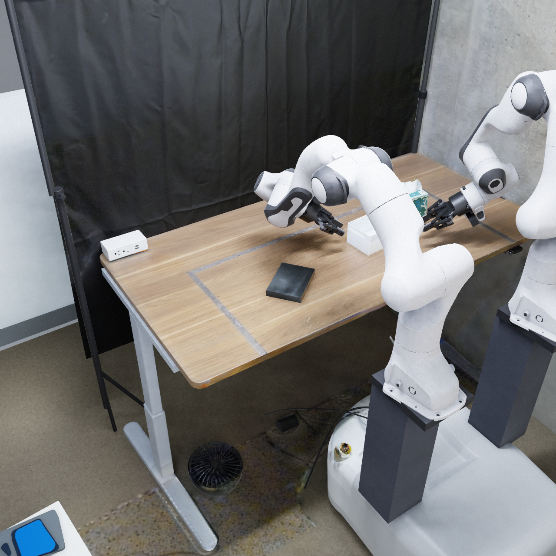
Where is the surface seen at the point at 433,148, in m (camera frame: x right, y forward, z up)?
(0.671, 2.782, 0.559)

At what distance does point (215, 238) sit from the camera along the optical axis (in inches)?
90.05

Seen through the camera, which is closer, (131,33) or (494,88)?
(131,33)

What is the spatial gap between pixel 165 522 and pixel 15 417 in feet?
2.82

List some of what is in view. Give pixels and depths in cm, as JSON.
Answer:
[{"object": "small white box", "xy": [112, 253], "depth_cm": 215.6}, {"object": "black box lid", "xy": [292, 283], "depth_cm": 204.0}]

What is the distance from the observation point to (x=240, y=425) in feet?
8.92

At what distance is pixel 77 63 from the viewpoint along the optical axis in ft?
6.05

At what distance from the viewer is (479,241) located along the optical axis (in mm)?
2276

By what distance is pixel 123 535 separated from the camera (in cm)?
231.3

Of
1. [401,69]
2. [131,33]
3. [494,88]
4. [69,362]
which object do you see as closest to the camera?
[131,33]

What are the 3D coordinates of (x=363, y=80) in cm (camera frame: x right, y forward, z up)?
(33.0, 249.0, 76.5)

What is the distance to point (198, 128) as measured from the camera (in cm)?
218.6

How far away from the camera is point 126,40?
189.1 cm

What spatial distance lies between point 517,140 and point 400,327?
1189mm

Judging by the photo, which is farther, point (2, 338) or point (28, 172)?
point (2, 338)

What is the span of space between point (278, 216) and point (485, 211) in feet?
3.10

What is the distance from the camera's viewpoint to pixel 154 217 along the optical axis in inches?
89.08

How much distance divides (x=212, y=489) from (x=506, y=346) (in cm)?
118.2
